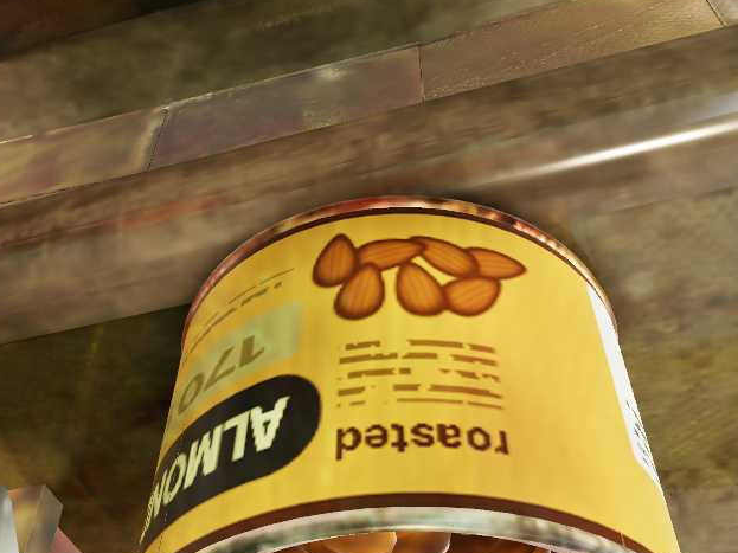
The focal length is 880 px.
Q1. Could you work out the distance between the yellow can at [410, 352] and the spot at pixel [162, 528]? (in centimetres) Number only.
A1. 4.0

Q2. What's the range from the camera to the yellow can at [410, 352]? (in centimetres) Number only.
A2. 11.8

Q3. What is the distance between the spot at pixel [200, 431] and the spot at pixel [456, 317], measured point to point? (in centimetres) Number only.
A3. 3.9

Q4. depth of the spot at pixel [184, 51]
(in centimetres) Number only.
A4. 31.8

